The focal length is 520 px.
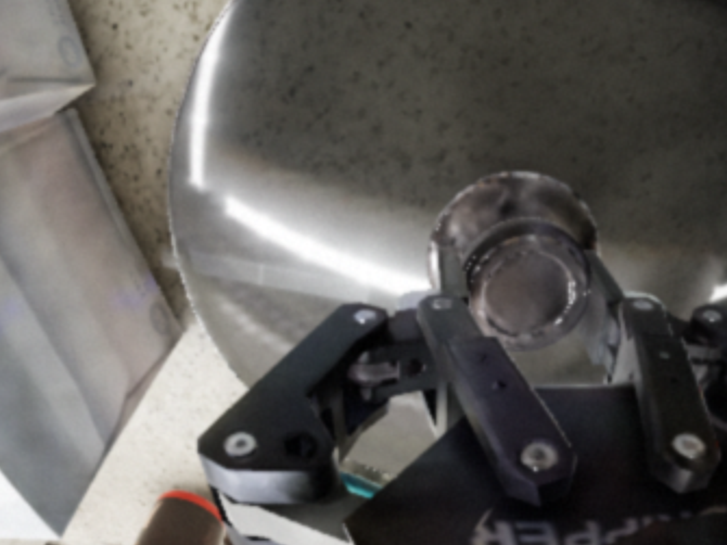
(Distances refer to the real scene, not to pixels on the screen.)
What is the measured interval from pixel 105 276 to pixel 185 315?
0.053 meters

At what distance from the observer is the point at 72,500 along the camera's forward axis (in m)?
0.143

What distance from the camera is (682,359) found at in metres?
0.089

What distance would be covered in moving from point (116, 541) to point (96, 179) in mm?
287

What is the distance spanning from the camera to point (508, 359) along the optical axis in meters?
0.094

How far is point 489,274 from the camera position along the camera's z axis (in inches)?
5.62

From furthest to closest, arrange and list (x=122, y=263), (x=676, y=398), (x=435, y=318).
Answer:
(x=122, y=263), (x=435, y=318), (x=676, y=398)

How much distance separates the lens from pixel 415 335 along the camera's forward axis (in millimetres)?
123

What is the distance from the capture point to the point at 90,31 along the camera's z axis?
0.626ft

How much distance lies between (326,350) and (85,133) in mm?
176

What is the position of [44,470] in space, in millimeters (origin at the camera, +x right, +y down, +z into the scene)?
(-103, 61, 137)

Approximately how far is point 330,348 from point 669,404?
0.221 ft

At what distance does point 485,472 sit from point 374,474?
21.4 centimetres

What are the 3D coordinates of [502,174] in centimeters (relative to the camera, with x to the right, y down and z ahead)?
(4.2, -3.0, 15.5)

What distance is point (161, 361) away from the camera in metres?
0.220

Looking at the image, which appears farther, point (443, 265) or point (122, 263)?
point (122, 263)

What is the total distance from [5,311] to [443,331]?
0.447ft

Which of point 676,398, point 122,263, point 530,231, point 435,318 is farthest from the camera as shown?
point 122,263

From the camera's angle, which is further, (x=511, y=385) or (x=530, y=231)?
(x=530, y=231)

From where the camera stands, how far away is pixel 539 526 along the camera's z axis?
0.067 metres

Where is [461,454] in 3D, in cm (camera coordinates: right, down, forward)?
(1.6, 3.1, 8.4)

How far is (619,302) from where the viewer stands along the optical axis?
0.413 ft
